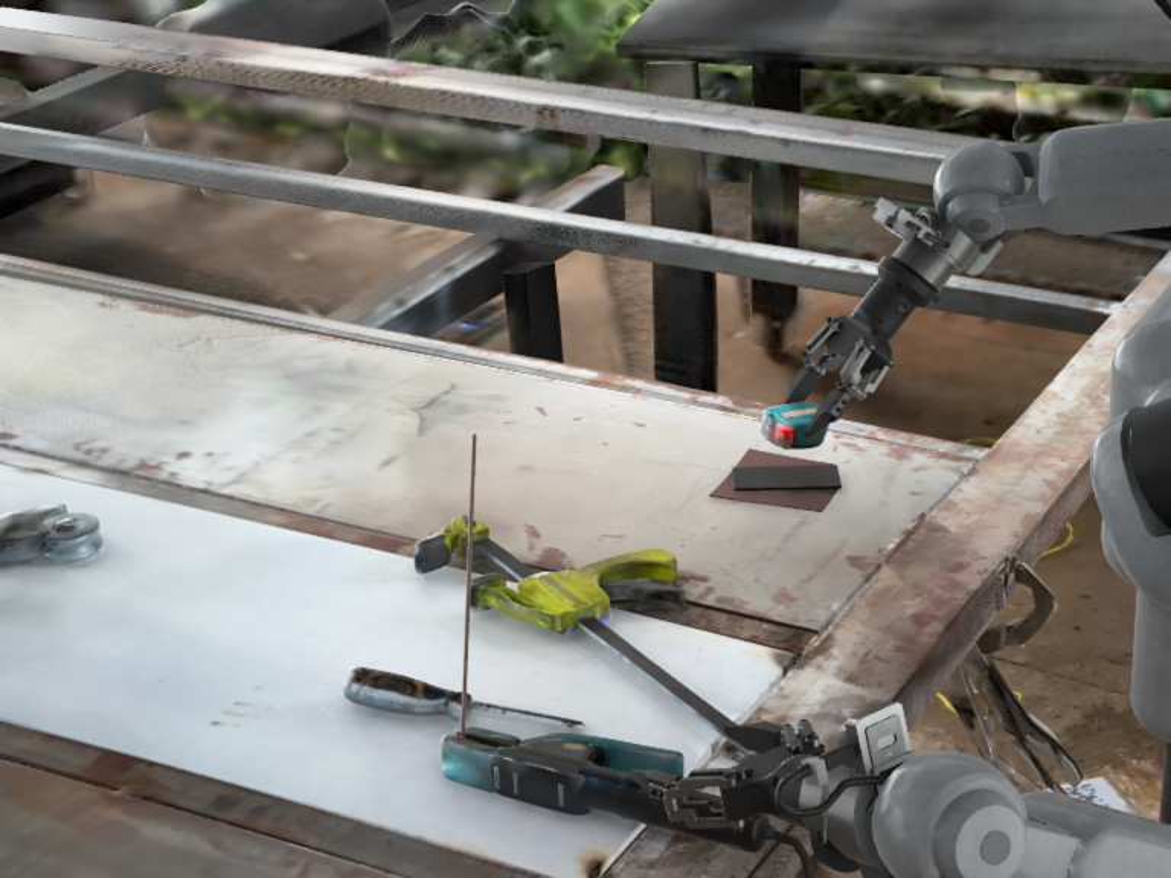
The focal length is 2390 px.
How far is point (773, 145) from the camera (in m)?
3.551
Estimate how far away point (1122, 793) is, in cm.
362.5
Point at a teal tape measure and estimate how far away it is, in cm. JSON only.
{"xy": [784, 422], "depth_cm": 247.5}
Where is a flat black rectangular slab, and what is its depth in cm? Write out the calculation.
Position in the image: (799, 479)
Edges: (733, 479), (839, 476)
Apparent size = √((839 − 733)² + (479 − 476)²) = 106 px
Actual size ≈ 11.0 cm
Depth = focal length × actual size / apparent size = 2390 × 11.0 / 106 = 248.0 cm
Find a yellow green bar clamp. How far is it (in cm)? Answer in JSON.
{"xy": [593, 583], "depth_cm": 223.1}
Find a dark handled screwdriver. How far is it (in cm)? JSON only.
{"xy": [380, 688], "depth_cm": 206.7}
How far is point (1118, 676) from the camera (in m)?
3.953
